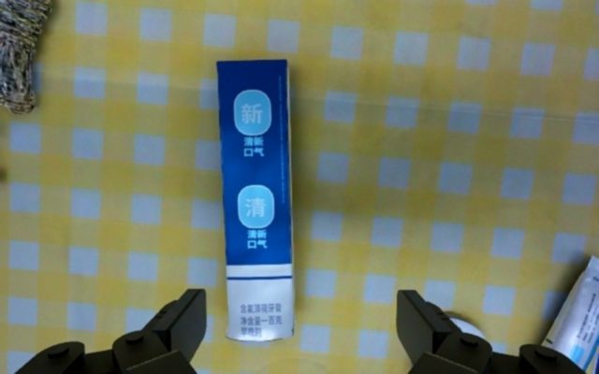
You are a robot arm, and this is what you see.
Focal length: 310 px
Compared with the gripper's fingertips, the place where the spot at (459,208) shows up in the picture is higher.
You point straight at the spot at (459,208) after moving 14 cm to the right and 2 cm up.
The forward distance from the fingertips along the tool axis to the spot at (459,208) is 14 cm.
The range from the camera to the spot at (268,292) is 25 cm.
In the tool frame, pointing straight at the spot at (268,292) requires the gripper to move down.
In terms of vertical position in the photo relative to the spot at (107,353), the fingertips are further up.
